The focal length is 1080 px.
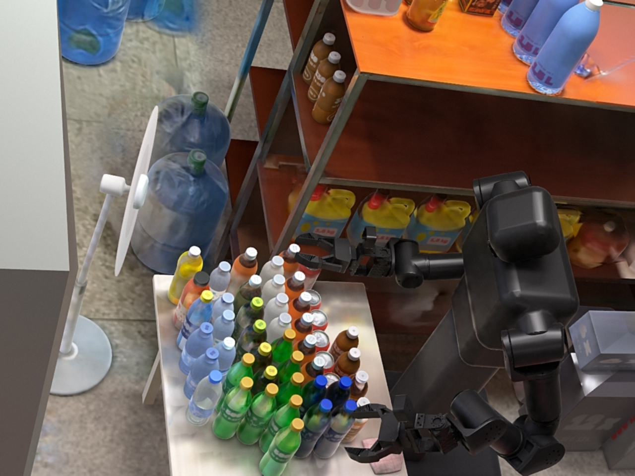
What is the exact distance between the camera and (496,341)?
2.561 meters

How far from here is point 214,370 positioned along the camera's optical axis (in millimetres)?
2616

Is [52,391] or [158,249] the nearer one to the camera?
[52,391]

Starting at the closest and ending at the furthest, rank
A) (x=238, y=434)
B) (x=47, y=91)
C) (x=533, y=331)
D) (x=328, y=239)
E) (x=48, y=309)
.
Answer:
1. (x=48, y=309)
2. (x=47, y=91)
3. (x=533, y=331)
4. (x=238, y=434)
5. (x=328, y=239)

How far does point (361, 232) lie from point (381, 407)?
0.757m

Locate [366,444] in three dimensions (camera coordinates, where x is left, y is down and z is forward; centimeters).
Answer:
(-13.0, 54.5, 285.6)

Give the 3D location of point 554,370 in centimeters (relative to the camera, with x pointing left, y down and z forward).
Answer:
(-54.0, 30.2, 246.5)

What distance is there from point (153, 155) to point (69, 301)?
2382 millimetres

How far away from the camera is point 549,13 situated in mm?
2655

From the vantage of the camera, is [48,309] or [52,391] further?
[52,391]

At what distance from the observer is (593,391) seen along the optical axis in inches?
134.52

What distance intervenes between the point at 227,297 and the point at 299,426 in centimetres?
42.1

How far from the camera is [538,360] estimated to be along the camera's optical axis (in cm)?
243.4

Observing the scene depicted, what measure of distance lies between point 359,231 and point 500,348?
71.3 cm

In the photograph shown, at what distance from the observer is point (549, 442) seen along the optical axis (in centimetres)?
257.3

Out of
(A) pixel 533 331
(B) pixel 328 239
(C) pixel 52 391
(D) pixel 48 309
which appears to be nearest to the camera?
(D) pixel 48 309

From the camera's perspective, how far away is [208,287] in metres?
2.797

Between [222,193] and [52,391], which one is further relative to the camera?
[222,193]

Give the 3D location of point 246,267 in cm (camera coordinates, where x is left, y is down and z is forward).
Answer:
(18.8, 7.7, 287.5)

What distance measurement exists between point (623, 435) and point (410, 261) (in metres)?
1.217

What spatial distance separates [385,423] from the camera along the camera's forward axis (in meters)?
2.479

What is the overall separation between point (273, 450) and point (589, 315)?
4.185ft

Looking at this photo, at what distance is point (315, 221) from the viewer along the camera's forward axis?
3097 millimetres
